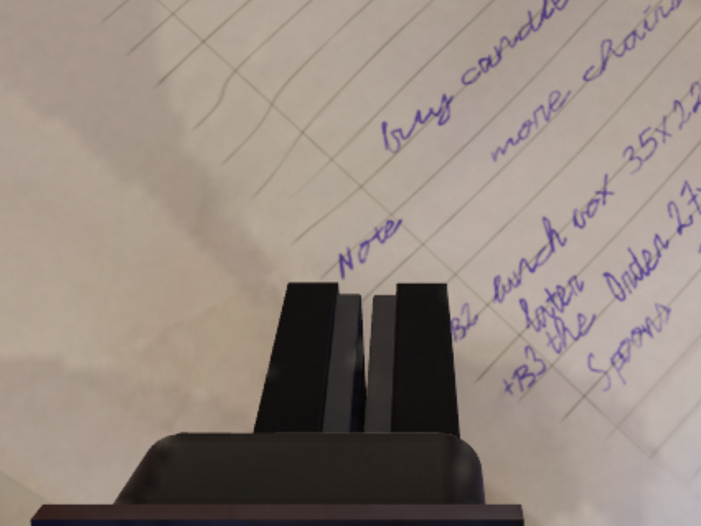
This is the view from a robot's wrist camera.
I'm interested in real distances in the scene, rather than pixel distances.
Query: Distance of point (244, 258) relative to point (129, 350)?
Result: 2.2 cm
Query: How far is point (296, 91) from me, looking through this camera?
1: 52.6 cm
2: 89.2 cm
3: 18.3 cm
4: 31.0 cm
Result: 3
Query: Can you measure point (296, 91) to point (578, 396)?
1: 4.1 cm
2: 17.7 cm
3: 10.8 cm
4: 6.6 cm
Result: 4
